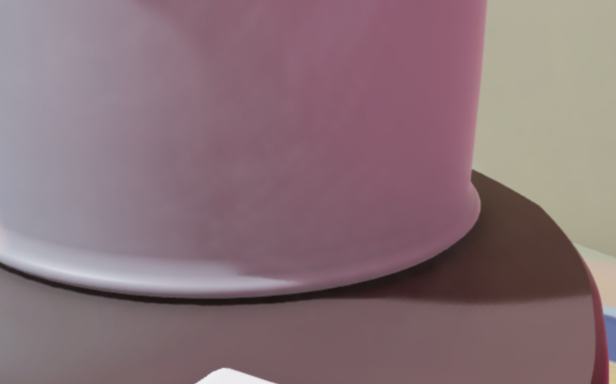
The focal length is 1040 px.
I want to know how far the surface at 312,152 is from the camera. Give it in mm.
269

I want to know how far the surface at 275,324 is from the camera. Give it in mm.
264

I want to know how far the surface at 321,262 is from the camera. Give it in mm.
281

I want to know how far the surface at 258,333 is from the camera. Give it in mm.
259

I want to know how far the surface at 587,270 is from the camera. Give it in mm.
301

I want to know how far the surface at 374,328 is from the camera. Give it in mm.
263

